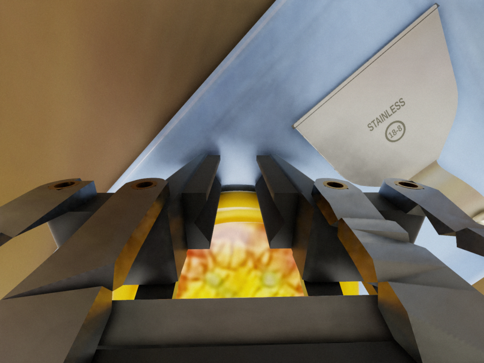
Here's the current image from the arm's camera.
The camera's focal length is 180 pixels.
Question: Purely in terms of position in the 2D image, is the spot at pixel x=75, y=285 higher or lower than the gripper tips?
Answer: In the 2D image, the spot at pixel x=75, y=285 appears lower than the gripper tips.

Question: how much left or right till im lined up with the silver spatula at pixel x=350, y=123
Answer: Should be 6.7 cm to the right.

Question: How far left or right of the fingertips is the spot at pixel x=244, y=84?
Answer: It comes to 0.4 cm to the right.

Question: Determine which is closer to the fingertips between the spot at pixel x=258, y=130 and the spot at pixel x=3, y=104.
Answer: The closer one is the spot at pixel x=258, y=130.

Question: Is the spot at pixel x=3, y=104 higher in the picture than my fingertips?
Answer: Yes.

